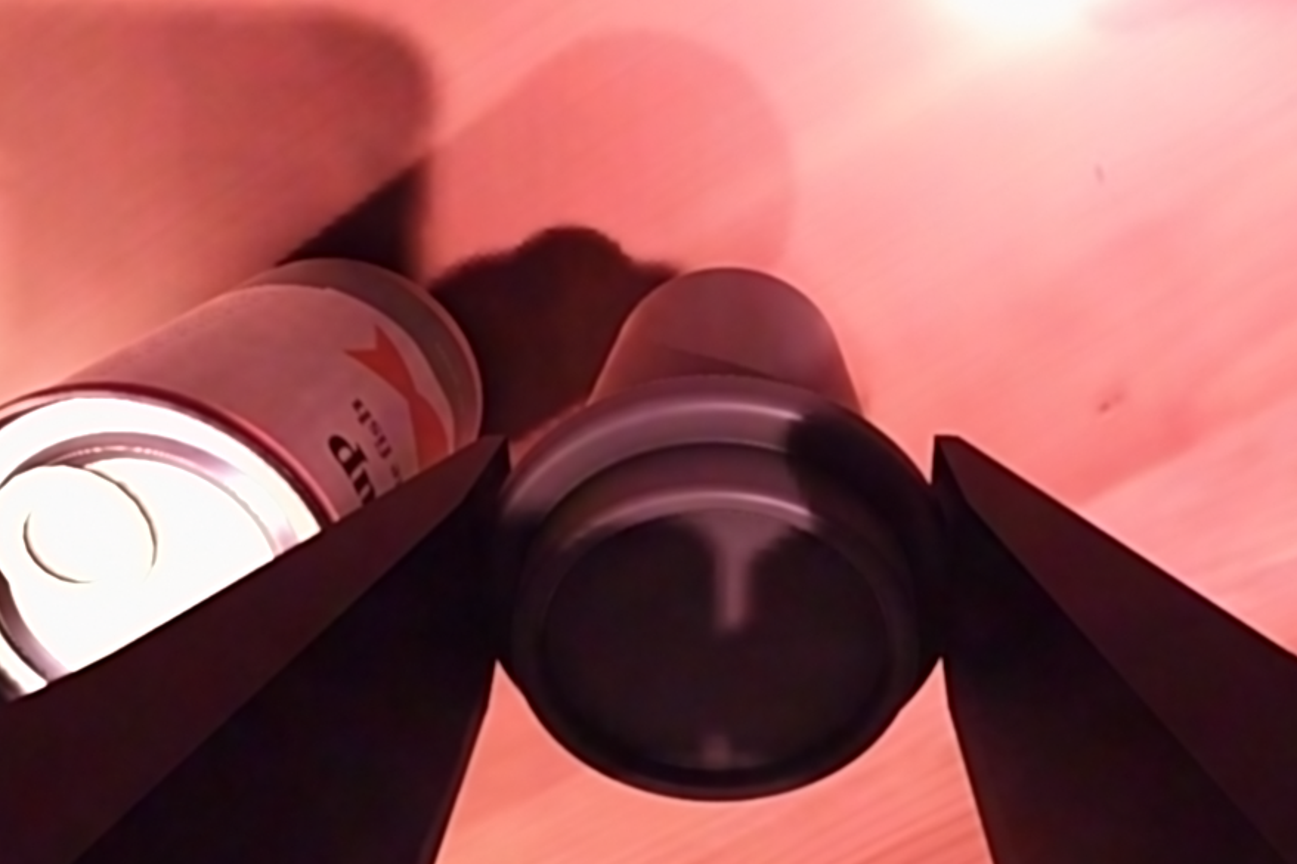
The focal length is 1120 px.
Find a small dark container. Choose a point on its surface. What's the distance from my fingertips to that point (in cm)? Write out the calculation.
Where the fingertips would meet: pixel (721, 501), depth ≈ 9.5 cm
Small dark container: pixel (720, 622), depth ≈ 8.0 cm
Forward = object depth - fingertip depth = 8.0 - 9.5 = -1.5 cm
Right of the fingertips ≈ 0.0 cm
Down from the fingertips ≈ 0.7 cm
Distance = sqrt(forward^2 + right^2 + down^2) = sqrt((-1.5)^2 + 0.0^2 + 0.7^2) = 1.7 cm
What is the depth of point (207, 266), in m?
0.213
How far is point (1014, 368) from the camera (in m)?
0.223
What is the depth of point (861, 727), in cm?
8.2
